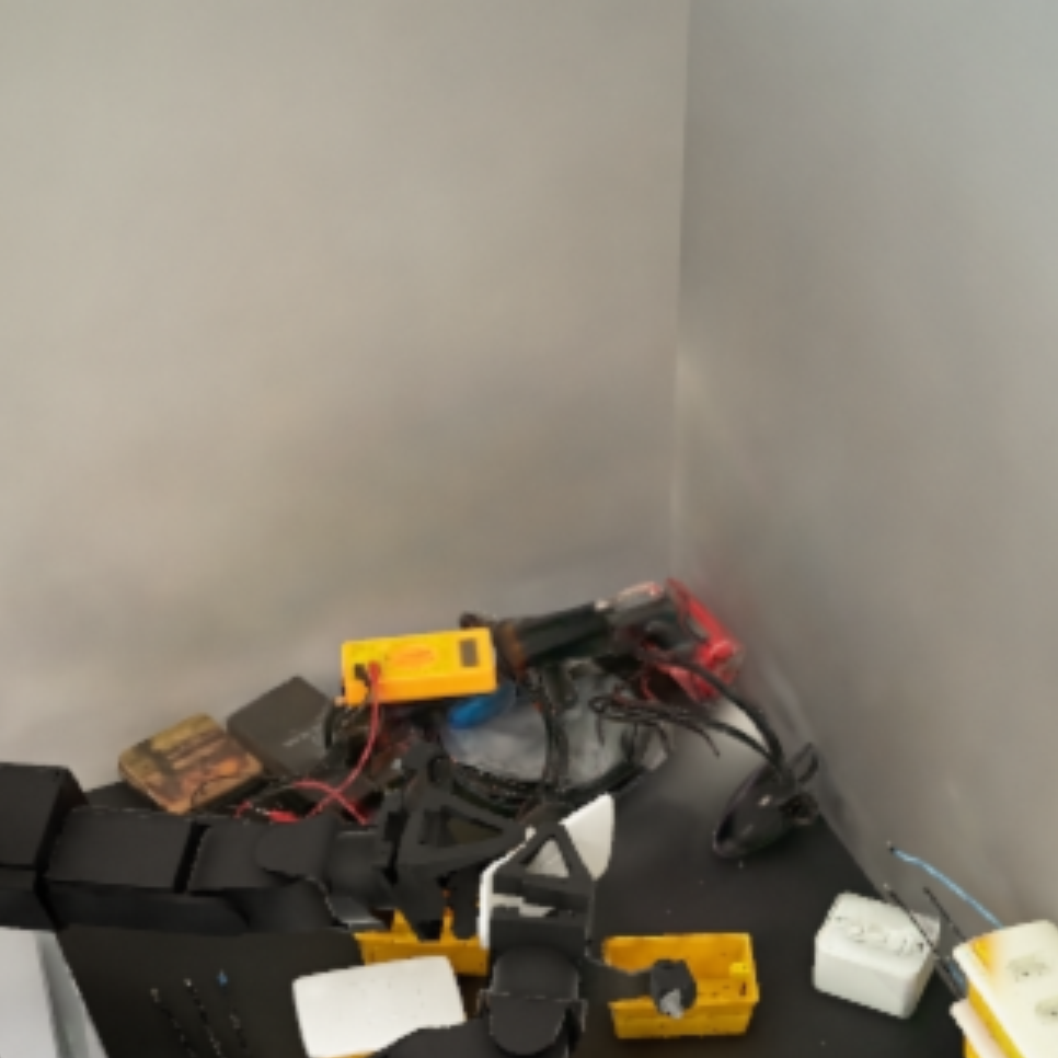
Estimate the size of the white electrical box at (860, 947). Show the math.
True size ~ 9.0 cm
Edge pixels: (818, 933), (932, 971)
Apparent size = sqrt((932 - 818)**2 + (971 - 933)**2) = 120 px
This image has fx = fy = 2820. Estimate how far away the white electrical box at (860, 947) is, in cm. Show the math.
Distance = focal length * true size / apparent size = 2820 * 9.0 / 120 = 211.5 cm
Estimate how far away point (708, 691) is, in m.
2.37
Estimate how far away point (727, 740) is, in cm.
235.2
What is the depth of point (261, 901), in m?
2.00
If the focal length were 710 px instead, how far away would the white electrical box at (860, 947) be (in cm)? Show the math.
Distance = focal length * true size / apparent size = 710 * 9.0 / 120 = 53.2 cm
